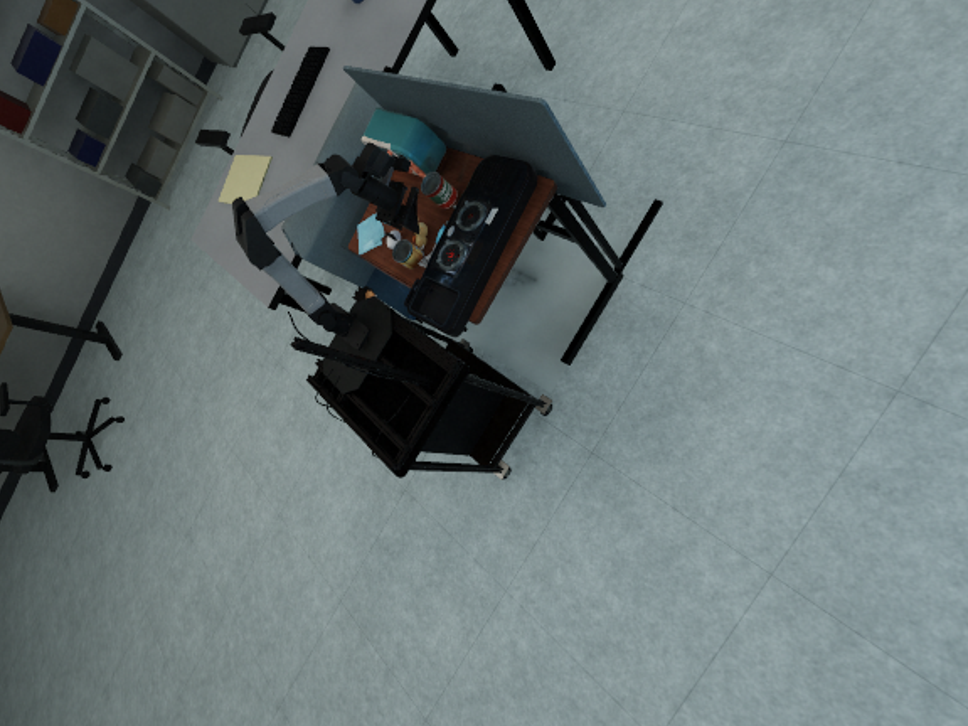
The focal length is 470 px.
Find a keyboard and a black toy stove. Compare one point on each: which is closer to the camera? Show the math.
Keyboard: pixel (300, 93), depth ≈ 176.7 cm
Black toy stove: pixel (490, 192), depth ≈ 118.2 cm
Comparison: 118.2 < 176.7
Answer: black toy stove
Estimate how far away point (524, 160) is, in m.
1.152
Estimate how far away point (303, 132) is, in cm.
173.3
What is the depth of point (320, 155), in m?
1.495
